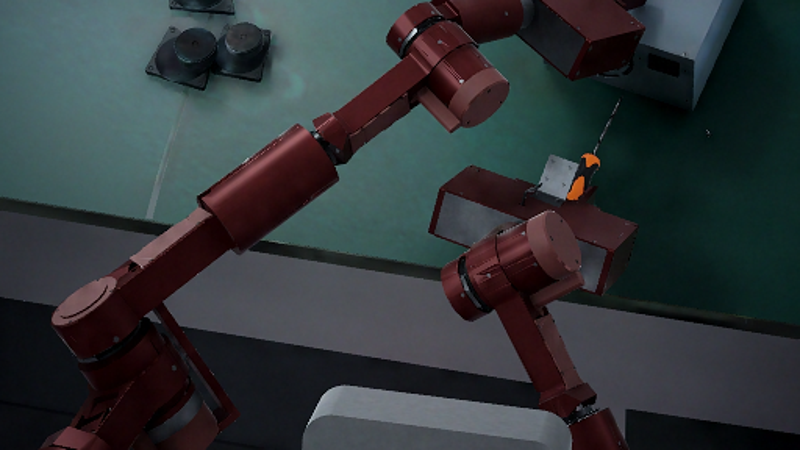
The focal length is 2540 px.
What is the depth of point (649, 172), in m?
2.359
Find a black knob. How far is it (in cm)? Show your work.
Pixel: (252, 46)
Edges: (235, 78), (248, 23)
Size in the image = √((248 − 235)² + (78 − 23)²) = 57 px
Physical size ≈ 5.4 cm
Distance from the camera = focal length × physical size ÷ size in the image = 2540 × 5.4 ÷ 57 = 240.6 cm
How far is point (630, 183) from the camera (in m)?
2.354
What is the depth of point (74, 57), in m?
2.476
